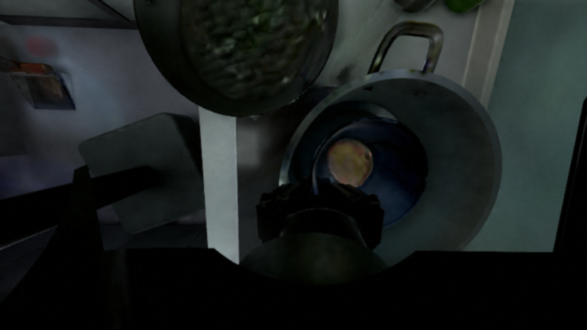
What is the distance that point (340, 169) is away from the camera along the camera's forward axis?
302 mm

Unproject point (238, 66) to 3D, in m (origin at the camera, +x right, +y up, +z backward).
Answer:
(-0.104, 0.186, -0.323)

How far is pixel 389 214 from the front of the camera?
27.1 cm

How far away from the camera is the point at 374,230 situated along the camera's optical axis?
112 mm

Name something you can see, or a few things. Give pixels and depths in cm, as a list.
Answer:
- round flat dough (350, 163): 29.8 cm
- wok (154, 14): 28.7 cm

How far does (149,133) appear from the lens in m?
0.904

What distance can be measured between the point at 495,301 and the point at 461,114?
25.9 cm

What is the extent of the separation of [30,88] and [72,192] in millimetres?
2032

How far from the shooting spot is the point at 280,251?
0.046 metres

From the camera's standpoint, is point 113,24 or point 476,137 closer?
point 476,137

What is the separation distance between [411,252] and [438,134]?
0.563 feet

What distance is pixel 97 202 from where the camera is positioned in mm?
654

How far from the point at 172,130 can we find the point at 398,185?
1.049 metres

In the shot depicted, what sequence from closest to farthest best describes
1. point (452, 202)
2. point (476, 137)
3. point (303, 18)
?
point (476, 137) → point (452, 202) → point (303, 18)

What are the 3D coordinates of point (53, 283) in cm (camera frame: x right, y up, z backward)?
(-1.4, -0.7, -1.0)

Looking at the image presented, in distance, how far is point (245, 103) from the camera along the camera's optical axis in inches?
13.46

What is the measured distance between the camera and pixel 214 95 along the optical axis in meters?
0.333

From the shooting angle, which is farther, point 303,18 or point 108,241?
point 108,241
